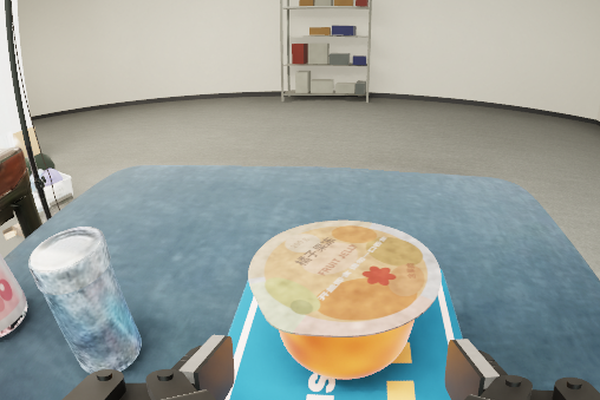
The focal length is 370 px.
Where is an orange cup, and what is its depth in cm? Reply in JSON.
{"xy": [351, 320], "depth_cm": 14.2}
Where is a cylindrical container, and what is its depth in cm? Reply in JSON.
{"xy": [82, 312], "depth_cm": 19.4}
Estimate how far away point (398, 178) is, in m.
0.555
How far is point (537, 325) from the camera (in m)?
0.281
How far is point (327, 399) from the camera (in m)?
0.170
